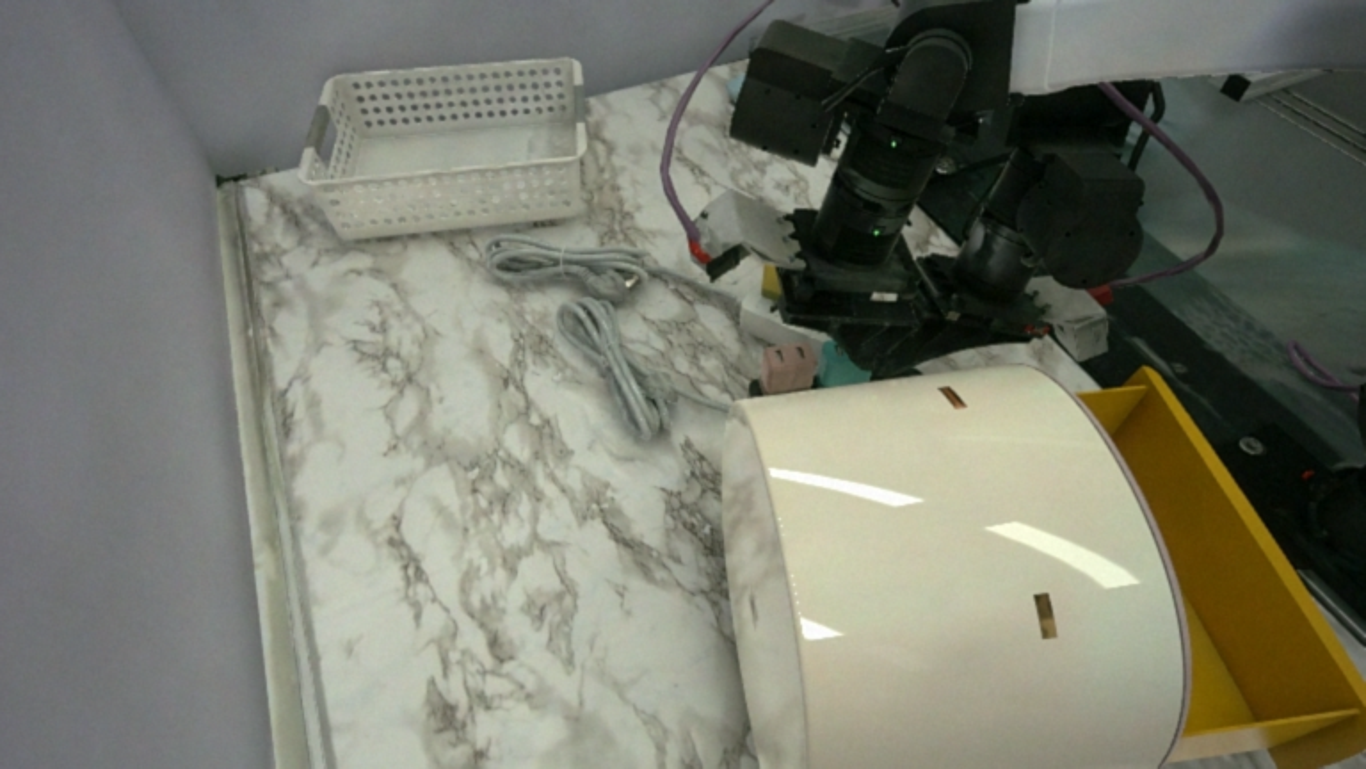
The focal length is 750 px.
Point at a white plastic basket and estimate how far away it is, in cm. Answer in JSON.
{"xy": [440, 180], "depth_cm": 77.7}
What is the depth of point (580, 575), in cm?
58.5
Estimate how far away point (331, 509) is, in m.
0.621
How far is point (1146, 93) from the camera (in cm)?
48.9
